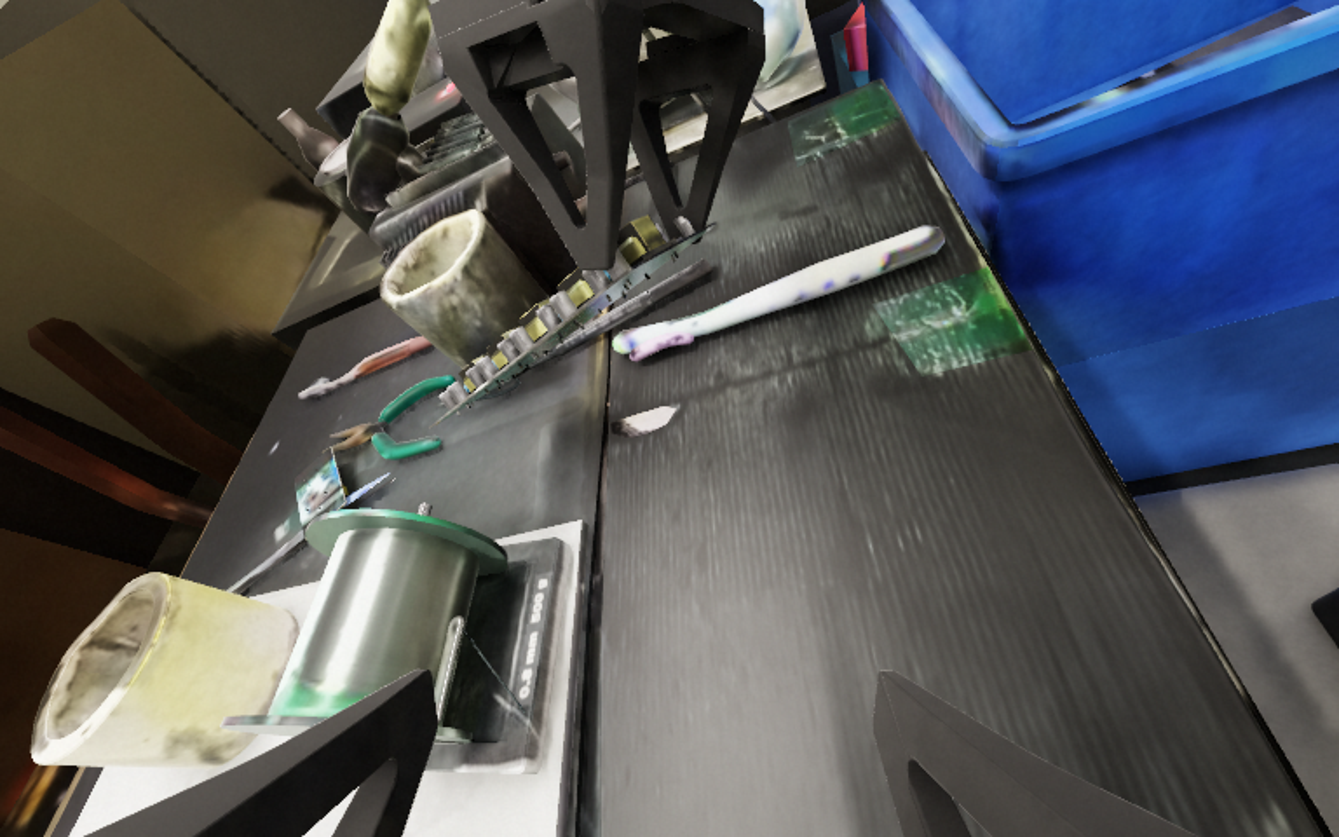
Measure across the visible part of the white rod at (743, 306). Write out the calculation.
Real size ≈ 20.5 cm
Endpoints: (617, 350), (944, 236)
Size in pixels = sqrt((944 - 617)^2 + (350 - 236)^2) = 346 px
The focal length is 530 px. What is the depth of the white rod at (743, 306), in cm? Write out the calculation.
Depth = focal length * real size / size in pixels = 530 * 20.5 / 346 = 31.4 cm
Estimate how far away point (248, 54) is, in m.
0.77
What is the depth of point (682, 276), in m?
0.37
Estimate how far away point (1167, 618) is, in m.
0.18
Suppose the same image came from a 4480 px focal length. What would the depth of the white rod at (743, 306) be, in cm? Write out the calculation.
Depth = focal length * real size / size in pixels = 4480 * 20.5 / 346 = 265.4 cm
